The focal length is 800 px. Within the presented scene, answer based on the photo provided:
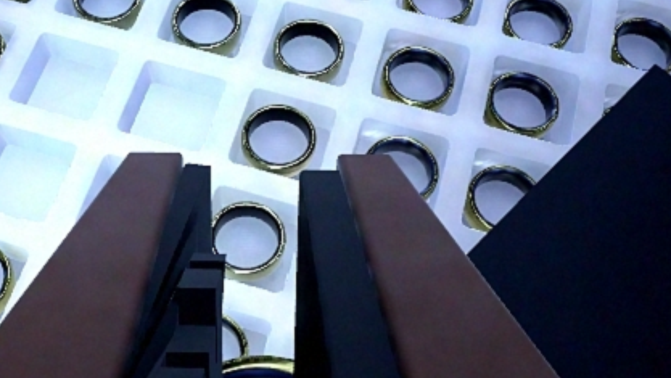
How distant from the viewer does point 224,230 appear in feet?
0.79

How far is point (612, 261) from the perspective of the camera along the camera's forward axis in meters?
0.13

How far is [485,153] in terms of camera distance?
0.25 m

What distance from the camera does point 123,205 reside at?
50 mm

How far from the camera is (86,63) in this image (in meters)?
0.26

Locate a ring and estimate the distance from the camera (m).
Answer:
[227, 8], 0.269 m

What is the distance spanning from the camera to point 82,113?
252 mm

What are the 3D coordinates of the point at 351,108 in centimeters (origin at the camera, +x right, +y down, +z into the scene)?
(0.4, -2.5, 24.9)

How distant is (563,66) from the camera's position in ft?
0.87

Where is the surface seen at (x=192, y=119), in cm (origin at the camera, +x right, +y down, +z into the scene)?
(-4.7, -2.2, 25.6)

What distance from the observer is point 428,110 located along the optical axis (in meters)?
0.26
